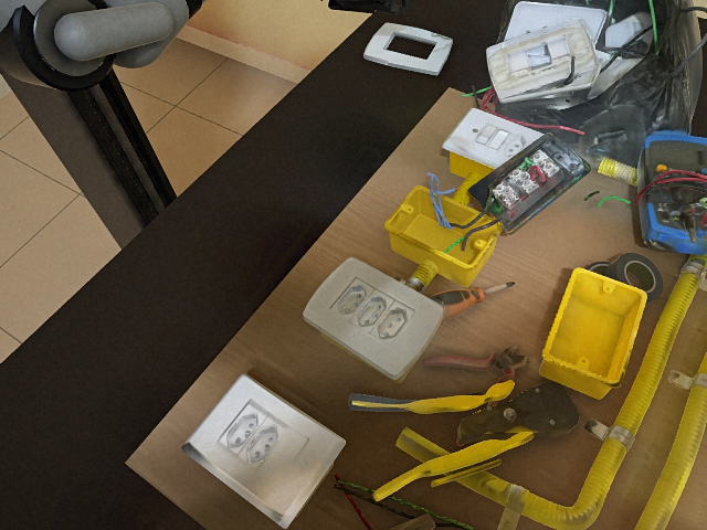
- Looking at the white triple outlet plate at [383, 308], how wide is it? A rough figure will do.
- about 8 cm
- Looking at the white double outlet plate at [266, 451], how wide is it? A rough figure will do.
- about 11 cm
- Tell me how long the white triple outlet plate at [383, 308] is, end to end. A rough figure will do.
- about 12 cm
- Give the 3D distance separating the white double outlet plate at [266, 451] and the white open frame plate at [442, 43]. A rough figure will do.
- about 63 cm
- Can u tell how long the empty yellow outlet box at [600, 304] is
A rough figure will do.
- about 11 cm
